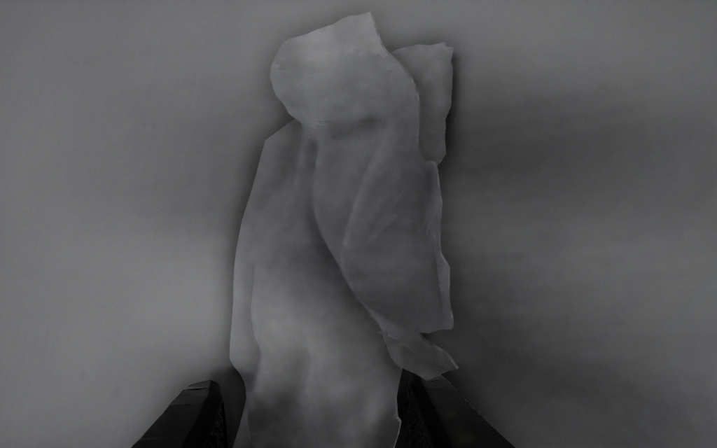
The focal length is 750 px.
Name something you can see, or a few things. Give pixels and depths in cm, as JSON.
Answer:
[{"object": "crumpled tissue", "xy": [330, 285], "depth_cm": 11.4}]

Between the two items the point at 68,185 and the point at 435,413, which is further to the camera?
the point at 68,185

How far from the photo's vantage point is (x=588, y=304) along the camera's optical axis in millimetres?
127

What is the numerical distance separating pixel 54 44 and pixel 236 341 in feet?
0.205

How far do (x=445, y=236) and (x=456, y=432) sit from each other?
0.041 metres

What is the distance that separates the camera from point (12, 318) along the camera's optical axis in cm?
13.3

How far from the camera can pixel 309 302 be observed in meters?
0.115

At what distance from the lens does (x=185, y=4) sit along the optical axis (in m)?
0.133

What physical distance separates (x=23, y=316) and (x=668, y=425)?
11.3cm

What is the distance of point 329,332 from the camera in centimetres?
11.3

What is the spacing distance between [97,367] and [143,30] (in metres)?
0.060

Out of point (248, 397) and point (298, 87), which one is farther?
point (248, 397)

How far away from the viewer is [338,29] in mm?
101

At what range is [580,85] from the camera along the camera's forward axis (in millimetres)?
129

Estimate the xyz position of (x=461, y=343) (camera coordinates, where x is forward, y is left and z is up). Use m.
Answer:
(0.128, -0.018, -0.020)

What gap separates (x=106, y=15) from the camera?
0.440ft

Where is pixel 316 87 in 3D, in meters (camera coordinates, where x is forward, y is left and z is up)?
(0.105, 0.006, 0.019)
